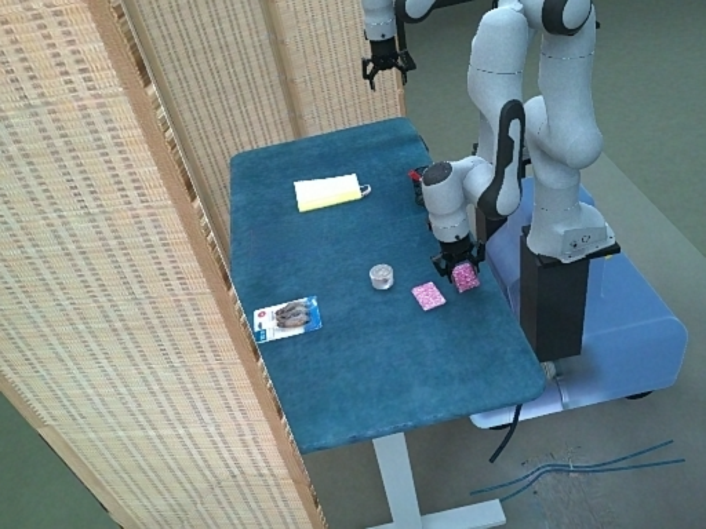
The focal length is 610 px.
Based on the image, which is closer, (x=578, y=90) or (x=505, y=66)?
(x=505, y=66)

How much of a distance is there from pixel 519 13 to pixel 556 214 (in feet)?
1.740

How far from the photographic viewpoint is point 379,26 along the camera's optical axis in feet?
5.623

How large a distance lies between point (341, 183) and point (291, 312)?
2.059ft

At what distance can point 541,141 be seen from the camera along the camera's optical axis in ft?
4.696

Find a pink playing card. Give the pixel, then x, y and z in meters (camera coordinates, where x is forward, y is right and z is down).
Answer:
(462, 284), at (1.553, 0.277, 0.051)

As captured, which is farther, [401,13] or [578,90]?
[401,13]

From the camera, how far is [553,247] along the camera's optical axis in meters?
1.587

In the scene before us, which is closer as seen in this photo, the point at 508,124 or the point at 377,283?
the point at 508,124

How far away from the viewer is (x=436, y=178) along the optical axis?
134.1 centimetres

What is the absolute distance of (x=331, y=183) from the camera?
2084 mm

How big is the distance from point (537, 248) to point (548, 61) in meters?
0.505

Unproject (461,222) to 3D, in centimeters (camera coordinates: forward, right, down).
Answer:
(140.2, 24.7, -9.6)

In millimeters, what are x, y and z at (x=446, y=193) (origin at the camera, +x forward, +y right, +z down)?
(1338, 203, -155)

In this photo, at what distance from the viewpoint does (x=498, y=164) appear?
1.277m

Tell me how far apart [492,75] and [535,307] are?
74.2 cm

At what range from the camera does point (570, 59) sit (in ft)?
4.226

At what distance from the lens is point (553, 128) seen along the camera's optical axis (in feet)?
4.497
